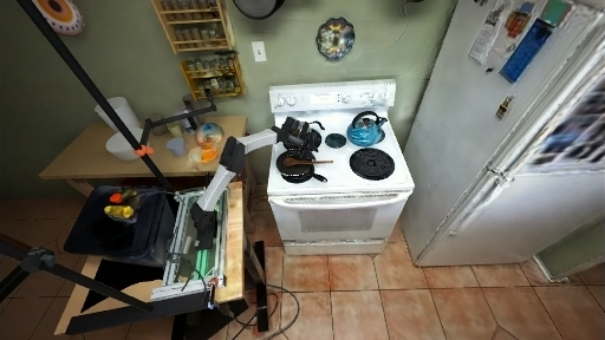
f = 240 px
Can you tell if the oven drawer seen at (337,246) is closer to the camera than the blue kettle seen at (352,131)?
no
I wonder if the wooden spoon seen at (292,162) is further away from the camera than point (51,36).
yes
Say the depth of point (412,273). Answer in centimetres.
175
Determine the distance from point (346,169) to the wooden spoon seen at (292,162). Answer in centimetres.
30
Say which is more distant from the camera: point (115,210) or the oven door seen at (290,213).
oven door seen at (290,213)
